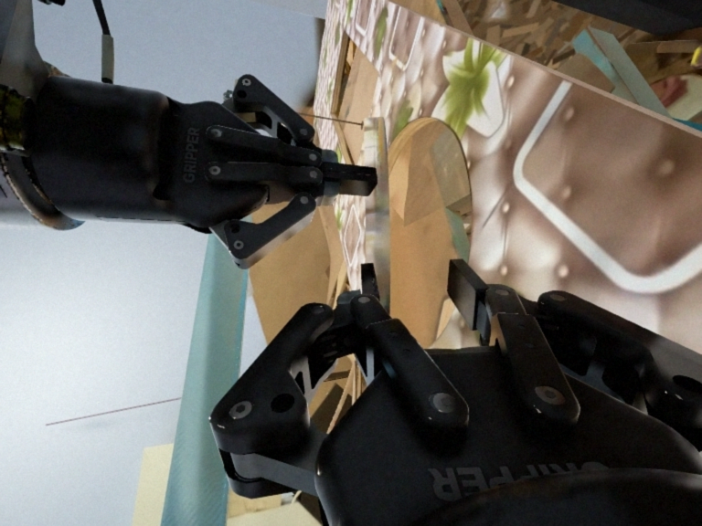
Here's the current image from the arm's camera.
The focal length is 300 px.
Quick one: depth of the surface at (x=124, y=145) in cm?
=> 14.5
Quick one: depth of the surface at (x=507, y=164) in cm?
=> 19.5
Quick one: depth of the surface at (x=262, y=458) in cm?
=> 7.4
Quick one: depth of the surface at (x=385, y=3) in cm?
=> 41.8
Quick one: depth of the surface at (x=559, y=8) in cm?
=> 118.7
Quick one: depth of the surface at (x=313, y=226) in cm?
=> 177.3
please estimate depth for the surface at (x=386, y=460)
Measure in cm.
=> 6.4
how far is the surface at (x=124, y=145) from the surface at (x=507, y=164) in real life
Measure in cm.
=> 21.4
